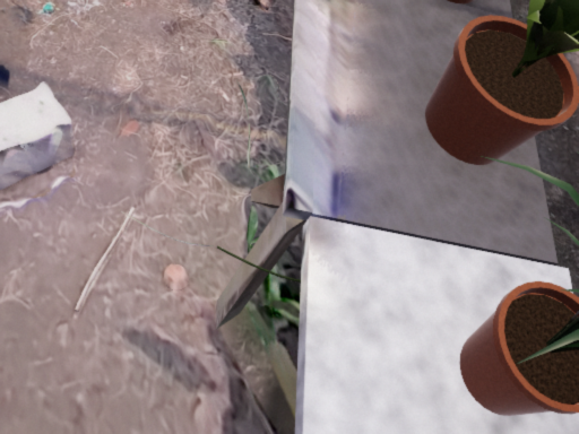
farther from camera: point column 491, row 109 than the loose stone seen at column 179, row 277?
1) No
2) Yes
1
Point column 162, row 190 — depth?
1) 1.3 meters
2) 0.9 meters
1
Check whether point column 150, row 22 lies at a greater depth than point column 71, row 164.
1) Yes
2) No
1
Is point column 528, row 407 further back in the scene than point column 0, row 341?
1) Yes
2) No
2
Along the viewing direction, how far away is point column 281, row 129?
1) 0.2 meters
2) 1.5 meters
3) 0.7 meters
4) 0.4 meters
2
